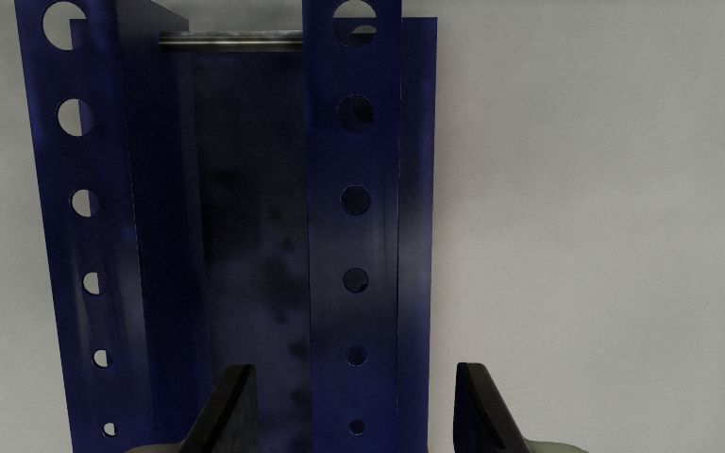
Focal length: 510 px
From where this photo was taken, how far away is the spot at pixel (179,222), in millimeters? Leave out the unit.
163
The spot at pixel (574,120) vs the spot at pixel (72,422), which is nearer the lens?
spot at pixel (72,422)
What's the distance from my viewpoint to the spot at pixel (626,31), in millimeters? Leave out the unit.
200
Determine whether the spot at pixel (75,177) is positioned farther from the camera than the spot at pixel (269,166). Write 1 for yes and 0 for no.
0
